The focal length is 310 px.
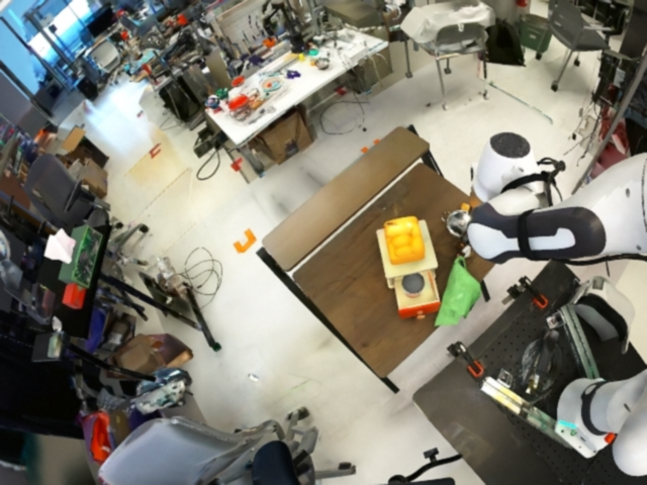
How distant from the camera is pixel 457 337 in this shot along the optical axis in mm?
1445

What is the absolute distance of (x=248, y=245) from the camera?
1.990m

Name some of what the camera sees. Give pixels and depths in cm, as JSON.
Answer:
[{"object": "green cloth", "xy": [468, 292], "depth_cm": 84.2}]

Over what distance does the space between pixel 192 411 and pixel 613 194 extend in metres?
2.048

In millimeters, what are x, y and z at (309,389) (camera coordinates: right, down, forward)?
(-71, 766, 1516)

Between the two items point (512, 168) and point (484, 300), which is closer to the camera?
point (512, 168)

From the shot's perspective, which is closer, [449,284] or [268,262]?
[449,284]

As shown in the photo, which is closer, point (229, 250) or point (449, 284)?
point (449, 284)

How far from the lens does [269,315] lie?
1749 mm

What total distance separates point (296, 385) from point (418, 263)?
3.520 feet

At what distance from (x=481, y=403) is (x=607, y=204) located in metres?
0.644

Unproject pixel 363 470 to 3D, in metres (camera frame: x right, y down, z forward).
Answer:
(0.198, 1.131, 1.267)

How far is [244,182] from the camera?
7.345 feet

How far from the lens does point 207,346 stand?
69.13 inches

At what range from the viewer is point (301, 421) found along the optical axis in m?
1.448

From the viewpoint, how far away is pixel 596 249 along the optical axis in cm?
24.5

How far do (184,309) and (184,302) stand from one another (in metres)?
0.050

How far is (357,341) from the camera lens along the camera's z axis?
0.892 metres
